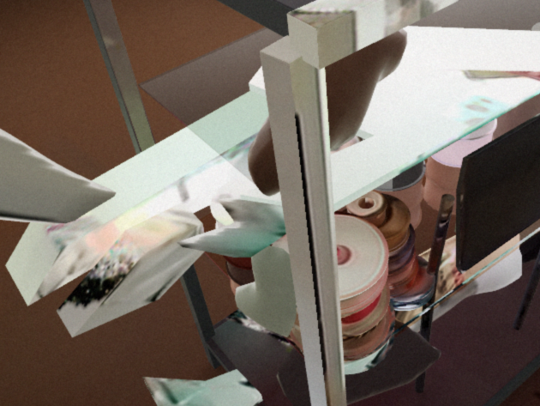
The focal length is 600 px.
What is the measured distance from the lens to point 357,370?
0.847 m

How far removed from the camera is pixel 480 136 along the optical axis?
0.936m

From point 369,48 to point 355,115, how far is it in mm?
76

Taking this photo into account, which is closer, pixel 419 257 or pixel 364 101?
pixel 364 101

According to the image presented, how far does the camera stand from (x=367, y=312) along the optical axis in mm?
783

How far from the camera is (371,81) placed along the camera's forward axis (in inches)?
27.31

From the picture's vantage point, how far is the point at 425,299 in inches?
36.20

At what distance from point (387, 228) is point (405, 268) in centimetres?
6.9

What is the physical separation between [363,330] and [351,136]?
10.22 inches

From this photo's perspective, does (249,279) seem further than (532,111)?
No

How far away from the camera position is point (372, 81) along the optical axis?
2.286ft

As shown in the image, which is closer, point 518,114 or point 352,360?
point 352,360

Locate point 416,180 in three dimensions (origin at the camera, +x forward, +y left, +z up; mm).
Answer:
(960, -237, 36)

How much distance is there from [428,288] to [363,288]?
0.214 meters

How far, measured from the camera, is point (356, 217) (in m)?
0.833

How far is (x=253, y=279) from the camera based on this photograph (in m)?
0.914

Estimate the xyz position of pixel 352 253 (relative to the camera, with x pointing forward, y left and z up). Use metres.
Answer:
(0.785, -0.110, -0.067)

